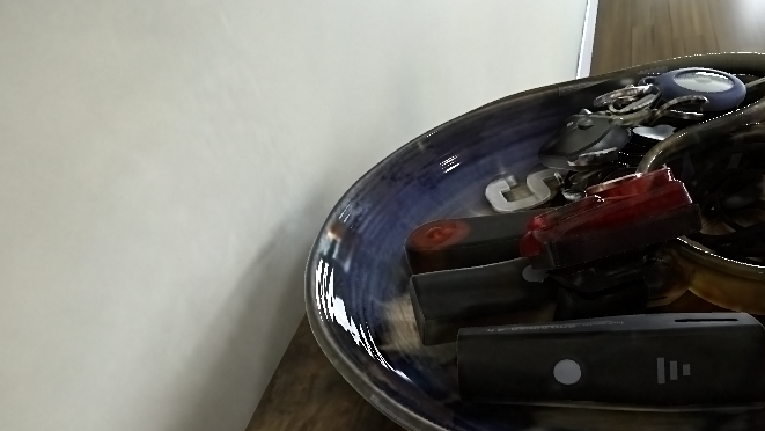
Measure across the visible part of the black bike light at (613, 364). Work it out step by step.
Real span ≈ 3.4 cm
Edge pixels: (613, 316), (613, 409)
Span in the image = 409 − 316 = 93 px
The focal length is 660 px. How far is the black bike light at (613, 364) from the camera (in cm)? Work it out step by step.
Distance from the camera = focal length × real span / span in the image = 660 × 3.4 / 93 = 24.1 cm
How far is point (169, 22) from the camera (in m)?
0.268
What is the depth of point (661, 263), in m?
0.247
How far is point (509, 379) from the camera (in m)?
0.241
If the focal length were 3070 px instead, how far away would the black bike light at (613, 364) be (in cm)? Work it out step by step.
Distance from the camera = focal length × real span / span in the image = 3070 × 3.4 / 93 = 112.2 cm
